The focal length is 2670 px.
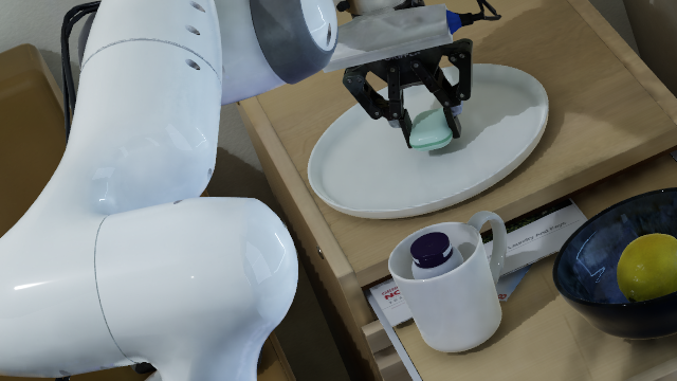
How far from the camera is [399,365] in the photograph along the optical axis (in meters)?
2.686

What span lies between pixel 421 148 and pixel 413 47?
176 mm

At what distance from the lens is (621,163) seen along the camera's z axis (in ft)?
8.768

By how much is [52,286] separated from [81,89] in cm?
19.3

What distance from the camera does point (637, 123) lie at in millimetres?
2702

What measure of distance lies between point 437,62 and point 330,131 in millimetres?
198

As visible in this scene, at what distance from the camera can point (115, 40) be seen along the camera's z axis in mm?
2029

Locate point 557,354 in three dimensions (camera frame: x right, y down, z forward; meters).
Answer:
(0.204, 0.152, 2.487)

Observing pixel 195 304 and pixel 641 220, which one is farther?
pixel 641 220

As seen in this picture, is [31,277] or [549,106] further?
[549,106]

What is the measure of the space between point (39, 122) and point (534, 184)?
2.013 feet

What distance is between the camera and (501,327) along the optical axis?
8.372ft

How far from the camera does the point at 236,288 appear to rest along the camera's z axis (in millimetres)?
1869

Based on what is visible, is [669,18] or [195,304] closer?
[195,304]

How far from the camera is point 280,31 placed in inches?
83.72

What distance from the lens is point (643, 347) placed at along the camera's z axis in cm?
245.1

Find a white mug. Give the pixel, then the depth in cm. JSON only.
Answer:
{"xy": [454, 316], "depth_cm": 250.1}

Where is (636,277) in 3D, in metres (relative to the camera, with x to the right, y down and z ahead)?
(0.273, 0.080, 2.449)
